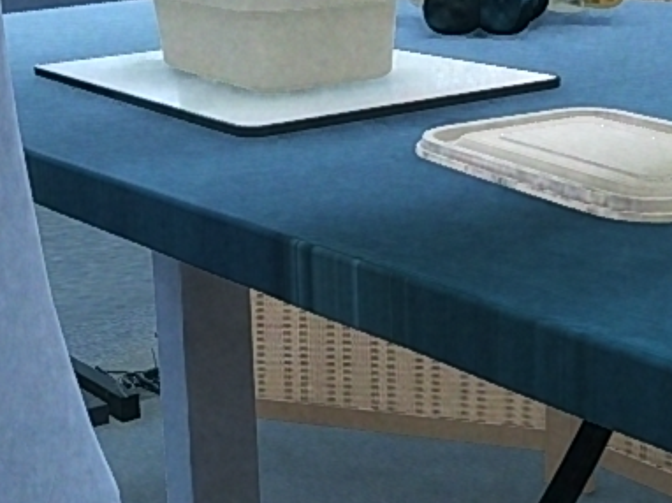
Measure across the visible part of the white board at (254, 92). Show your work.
Real size ≈ 26.8 cm
Edge pixels: (96, 94), (543, 90)
Size in the image = √((543 − 96)² + (94 − 90)²) = 447 px
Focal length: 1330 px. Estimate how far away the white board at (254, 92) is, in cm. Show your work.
Distance from the camera = focal length × real size / size in the image = 1330 × 26.8 / 447 = 79.7 cm
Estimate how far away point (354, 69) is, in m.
0.799
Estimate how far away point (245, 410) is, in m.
1.299
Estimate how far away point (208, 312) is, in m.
1.253
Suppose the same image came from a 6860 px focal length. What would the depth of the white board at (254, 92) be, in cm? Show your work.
Distance from the camera = focal length × real size / size in the image = 6860 × 26.8 / 447 = 411.3 cm
